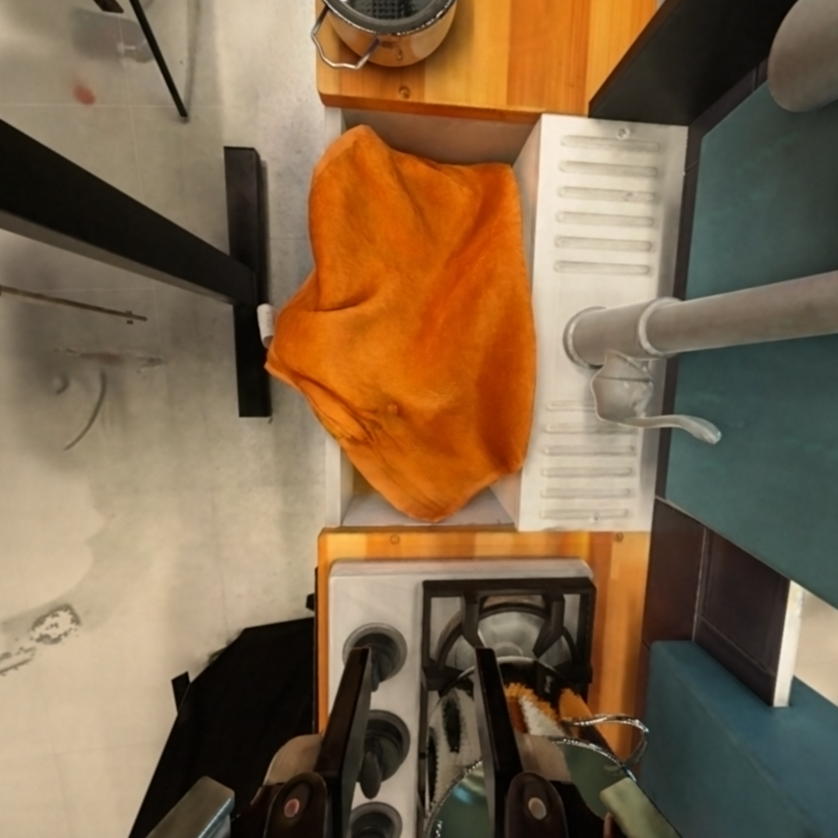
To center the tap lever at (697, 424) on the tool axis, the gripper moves 13.5 centimetres to the right and 8.2 centimetres up.
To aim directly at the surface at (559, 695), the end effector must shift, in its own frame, down.
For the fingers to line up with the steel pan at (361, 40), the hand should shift 4.2 centimetres to the left.
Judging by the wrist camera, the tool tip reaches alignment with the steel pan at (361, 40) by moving up.
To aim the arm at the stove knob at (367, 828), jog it 4.9 centimetres to the left and 25.4 centimetres down.
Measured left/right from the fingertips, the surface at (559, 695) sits 8.5 centimetres to the right.
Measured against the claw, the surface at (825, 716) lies right.
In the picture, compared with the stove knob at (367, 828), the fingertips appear higher.
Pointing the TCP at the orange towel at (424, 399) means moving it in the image up.
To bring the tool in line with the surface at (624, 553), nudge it right.
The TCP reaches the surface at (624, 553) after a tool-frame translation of 17.1 centimetres to the right, 4.6 centimetres down and 16.0 centimetres forward.
